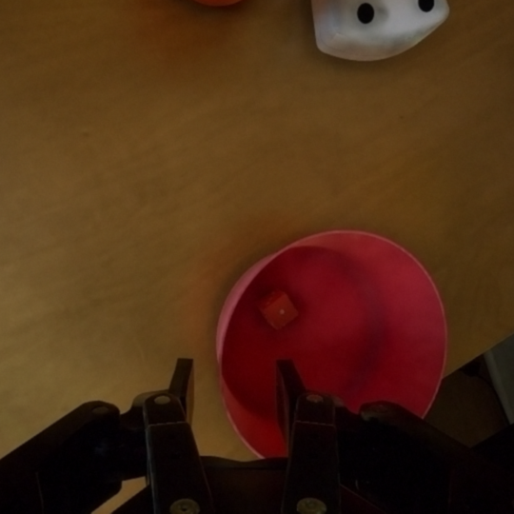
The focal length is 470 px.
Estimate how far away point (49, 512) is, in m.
0.13
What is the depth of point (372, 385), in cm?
27.0
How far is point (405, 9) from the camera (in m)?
0.22
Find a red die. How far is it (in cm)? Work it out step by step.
Position in the image: (277, 314)
Opposite edges: (267, 295), (287, 322)
Size in the image = sqrt((287 - 267)^2 + (322 - 295)^2) = 34 px
Physical size: about 1.8 cm
Distance from the camera = focal length * physical size / size in the image = 470 * 1.8 / 34 = 24.9 cm
